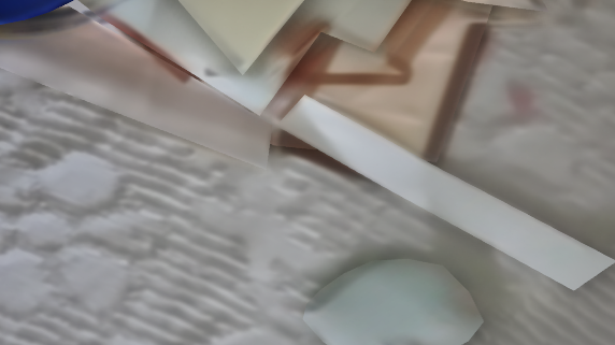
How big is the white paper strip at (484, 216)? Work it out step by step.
Actual size: about 14.8 cm
Edge pixels: (288, 111), (595, 276)
Apparent size = sqrt((595 - 288)^2 + (276 - 111)^2) = 349 px
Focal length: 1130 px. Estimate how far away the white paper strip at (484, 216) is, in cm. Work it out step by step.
Depth = focal length * actual size / apparent size = 1130 * 14.8 / 349 = 47.9 cm
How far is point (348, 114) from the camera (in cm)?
49.1
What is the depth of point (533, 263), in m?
0.474
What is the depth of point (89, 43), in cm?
50.0
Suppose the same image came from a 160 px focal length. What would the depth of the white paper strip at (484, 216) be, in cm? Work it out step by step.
Depth = focal length * actual size / apparent size = 160 * 14.8 / 349 = 6.8 cm
